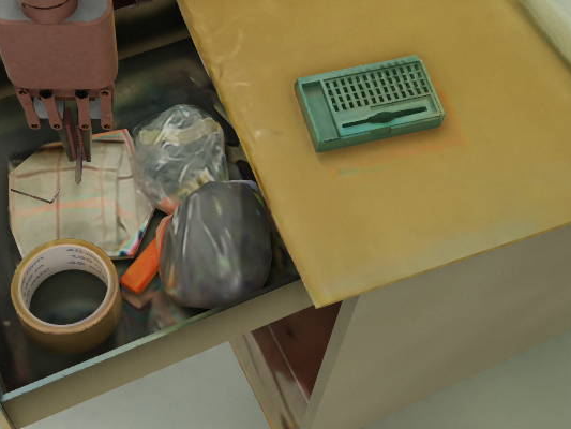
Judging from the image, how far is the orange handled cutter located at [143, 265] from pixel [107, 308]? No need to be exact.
Roughly 7 centimetres.

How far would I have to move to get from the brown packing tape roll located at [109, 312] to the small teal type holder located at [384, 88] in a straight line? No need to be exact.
Roughly 31 centimetres.

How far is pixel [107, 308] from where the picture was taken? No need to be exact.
Roughly 82 centimetres.

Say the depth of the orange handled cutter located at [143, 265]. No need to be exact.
Roughly 88 centimetres.

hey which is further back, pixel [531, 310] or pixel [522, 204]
Pixel [531, 310].

